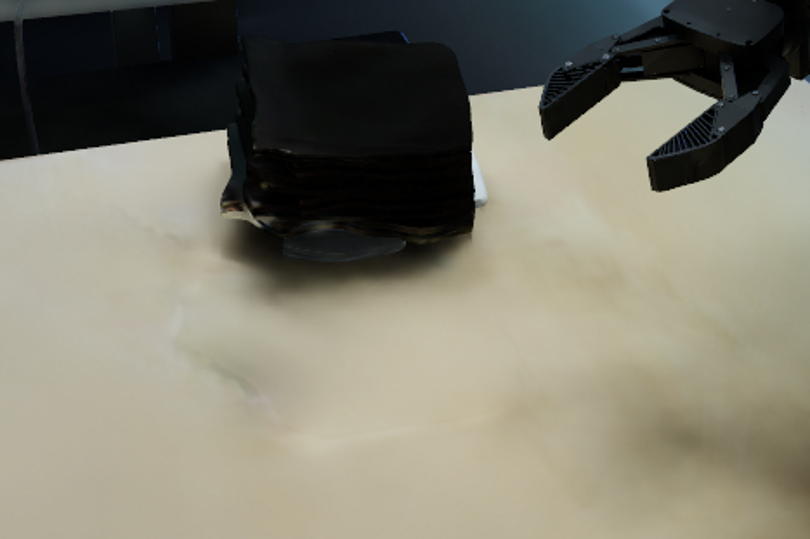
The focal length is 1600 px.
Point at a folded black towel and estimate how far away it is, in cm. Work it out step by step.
Pixel: (292, 90)
Endpoints: (253, 98), (469, 105)
Span in the image = sqrt((469 - 253)^2 + (105 - 98)^2) = 216 px
Real span: about 17.0 cm
Distance = focal length * real span / span in the image = 1600 * 17.0 / 216 = 125.9 cm
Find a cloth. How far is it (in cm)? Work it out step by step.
Pixel: (316, 246)
Endpoints: (282, 245), (405, 245)
Span in the image = 405 - 282 = 123 px
Real span: about 9.7 cm
Distance = focal length * real span / span in the image = 1600 * 9.7 / 123 = 126.2 cm
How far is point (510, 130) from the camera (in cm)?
142.4
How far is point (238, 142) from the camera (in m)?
1.34
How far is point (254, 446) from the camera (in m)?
1.06
